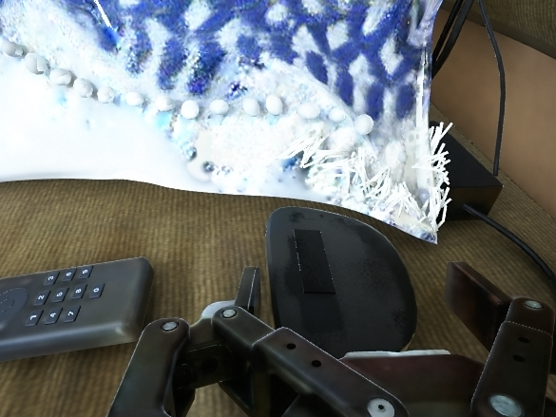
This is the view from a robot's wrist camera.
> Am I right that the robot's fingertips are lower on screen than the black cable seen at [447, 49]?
yes
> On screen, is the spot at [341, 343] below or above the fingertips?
below
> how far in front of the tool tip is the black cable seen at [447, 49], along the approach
11.8 centimeters
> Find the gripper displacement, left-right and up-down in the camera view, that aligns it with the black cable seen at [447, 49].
right: 9.2 centimeters, up: 12.6 centimeters
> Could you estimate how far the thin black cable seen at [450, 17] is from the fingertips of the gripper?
21.9 centimeters
